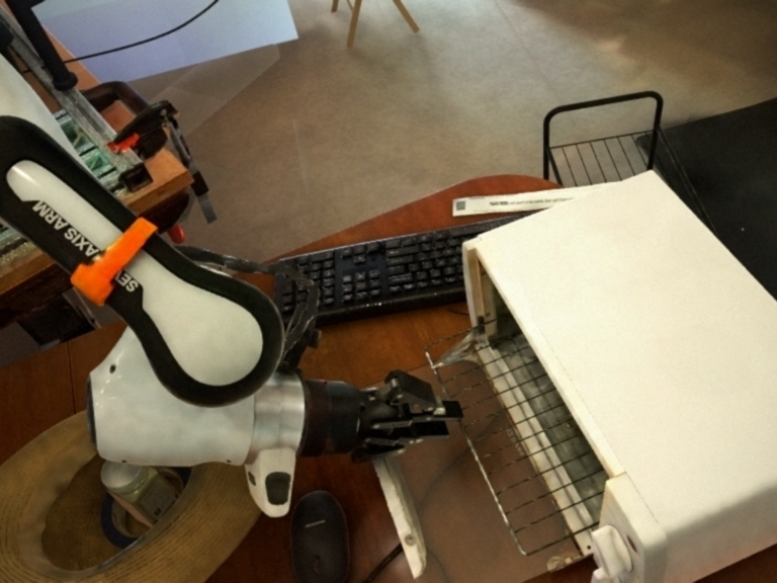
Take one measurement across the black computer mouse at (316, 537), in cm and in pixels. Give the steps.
Actual size ≈ 6.0 cm
Opposite edges: (290, 539), (347, 535)
Apparent size = sqrt((347 - 290)^2 + (539 - 535)^2) = 57 px
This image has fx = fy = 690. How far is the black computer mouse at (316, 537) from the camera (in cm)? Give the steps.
Distance from the camera = focal length * actual size / apparent size = 690 * 6.0 / 57 = 72.6 cm
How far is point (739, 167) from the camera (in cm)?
210.4
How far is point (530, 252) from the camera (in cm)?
69.5
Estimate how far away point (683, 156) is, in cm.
216.6
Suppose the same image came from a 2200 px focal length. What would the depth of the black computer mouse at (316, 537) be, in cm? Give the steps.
Distance from the camera = focal length * actual size / apparent size = 2200 * 6.0 / 57 = 231.6 cm
